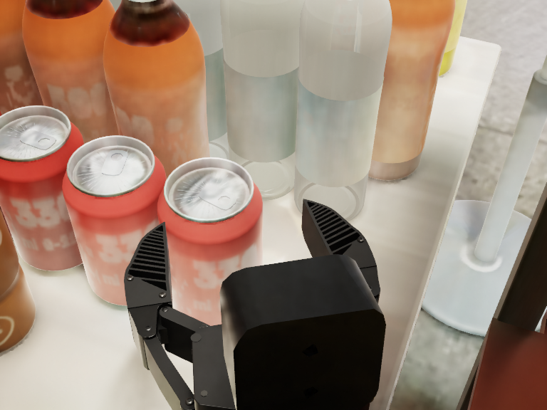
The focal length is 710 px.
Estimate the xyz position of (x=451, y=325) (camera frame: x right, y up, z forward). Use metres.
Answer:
(0.284, -0.192, 1.134)

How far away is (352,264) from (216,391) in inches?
4.21

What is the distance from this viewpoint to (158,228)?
404 mm

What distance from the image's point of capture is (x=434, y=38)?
49.9cm

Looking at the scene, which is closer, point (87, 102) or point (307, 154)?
point (87, 102)

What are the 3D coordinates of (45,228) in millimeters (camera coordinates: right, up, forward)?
(-156, -16, 485)

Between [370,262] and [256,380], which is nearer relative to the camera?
[256,380]

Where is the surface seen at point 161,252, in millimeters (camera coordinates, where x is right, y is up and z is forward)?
(-62, -26, 391)

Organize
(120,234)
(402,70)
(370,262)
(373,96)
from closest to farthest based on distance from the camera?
(370,262), (120,234), (373,96), (402,70)

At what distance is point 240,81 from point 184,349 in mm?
211

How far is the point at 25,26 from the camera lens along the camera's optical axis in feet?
1.50

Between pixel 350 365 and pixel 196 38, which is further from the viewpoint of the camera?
pixel 196 38

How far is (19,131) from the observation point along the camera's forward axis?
474 millimetres

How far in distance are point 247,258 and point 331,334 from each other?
0.752 feet

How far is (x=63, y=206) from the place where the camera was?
47.8 cm

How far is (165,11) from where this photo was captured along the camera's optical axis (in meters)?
0.43

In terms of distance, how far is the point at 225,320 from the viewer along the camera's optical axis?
0.23 metres

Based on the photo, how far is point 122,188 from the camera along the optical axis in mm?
437

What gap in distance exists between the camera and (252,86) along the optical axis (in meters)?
0.50

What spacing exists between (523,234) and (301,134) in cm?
85.5

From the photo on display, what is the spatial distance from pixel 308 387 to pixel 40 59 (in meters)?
0.32

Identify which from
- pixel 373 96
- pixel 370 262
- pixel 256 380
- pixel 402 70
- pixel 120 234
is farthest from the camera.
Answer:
pixel 402 70

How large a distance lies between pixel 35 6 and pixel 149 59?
86 mm
